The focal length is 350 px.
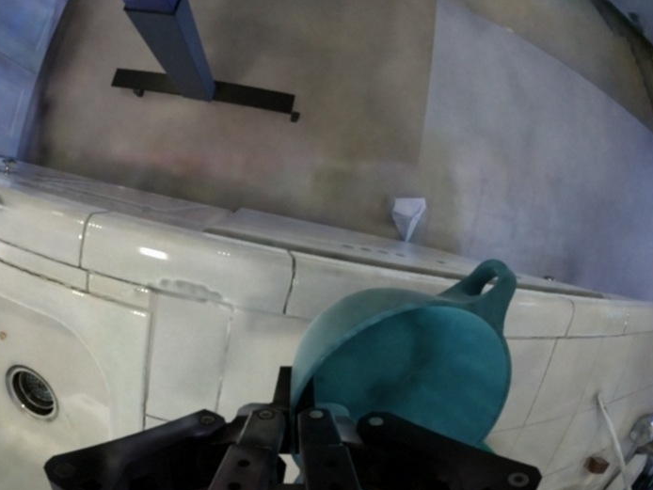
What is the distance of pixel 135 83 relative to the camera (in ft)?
3.006

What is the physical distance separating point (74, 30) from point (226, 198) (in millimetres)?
925

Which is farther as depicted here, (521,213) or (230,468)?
(521,213)

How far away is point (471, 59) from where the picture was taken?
1.223 m

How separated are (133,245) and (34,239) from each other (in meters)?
0.089

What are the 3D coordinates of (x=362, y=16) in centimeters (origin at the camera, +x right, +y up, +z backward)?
(15.1, 86.2, -110.6)

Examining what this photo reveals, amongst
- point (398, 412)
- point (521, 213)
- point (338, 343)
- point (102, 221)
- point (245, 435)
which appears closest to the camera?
point (245, 435)

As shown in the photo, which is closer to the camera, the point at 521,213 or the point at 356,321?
the point at 356,321

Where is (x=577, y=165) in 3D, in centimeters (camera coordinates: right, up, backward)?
(129.9, 35.8, -142.2)

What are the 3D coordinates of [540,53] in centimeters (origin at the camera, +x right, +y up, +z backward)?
(109.5, 91.0, -130.3)

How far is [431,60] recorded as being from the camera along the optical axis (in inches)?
46.68

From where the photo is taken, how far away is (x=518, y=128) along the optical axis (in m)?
1.310

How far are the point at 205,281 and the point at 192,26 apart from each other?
577 millimetres

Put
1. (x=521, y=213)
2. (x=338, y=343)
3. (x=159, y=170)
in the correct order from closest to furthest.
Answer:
(x=338, y=343) → (x=159, y=170) → (x=521, y=213)

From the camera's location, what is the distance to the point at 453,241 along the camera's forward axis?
129.6cm

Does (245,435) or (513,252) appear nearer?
(245,435)

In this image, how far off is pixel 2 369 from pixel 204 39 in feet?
3.743

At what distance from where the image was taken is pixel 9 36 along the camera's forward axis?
57.0 cm

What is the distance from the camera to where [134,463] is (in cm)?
7.0

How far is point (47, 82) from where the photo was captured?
0.886 metres

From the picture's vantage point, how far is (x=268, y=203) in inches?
44.47

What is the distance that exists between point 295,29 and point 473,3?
2.837 feet

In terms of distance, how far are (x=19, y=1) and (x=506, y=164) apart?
6.229 feet
